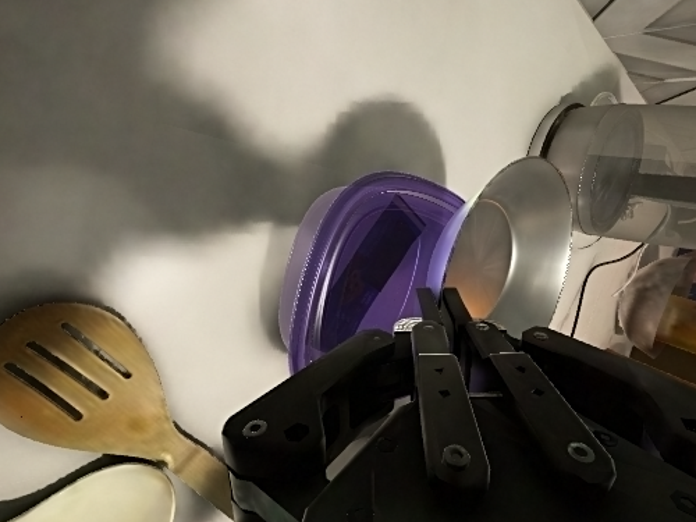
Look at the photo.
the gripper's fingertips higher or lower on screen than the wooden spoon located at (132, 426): Higher.
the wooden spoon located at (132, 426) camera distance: 8.3 in.
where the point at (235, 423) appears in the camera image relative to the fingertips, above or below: Below.
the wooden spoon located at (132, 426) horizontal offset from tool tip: 6.7 in to the left.
